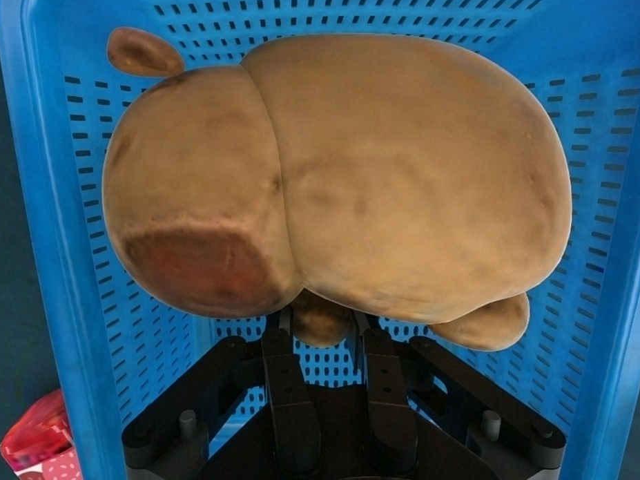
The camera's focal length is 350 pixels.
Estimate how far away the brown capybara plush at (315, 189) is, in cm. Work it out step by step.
Physical size ≈ 17.9 cm
Endpoints: (102, 184), (571, 196)
Size in the image = √((571 − 102)² + (196 − 184)²) = 469 px
Distance = focal length × physical size ÷ size in the image = 350 × 17.9 ÷ 469 = 13.4 cm
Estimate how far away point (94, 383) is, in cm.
15.9
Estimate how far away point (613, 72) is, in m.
0.148
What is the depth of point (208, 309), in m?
0.137
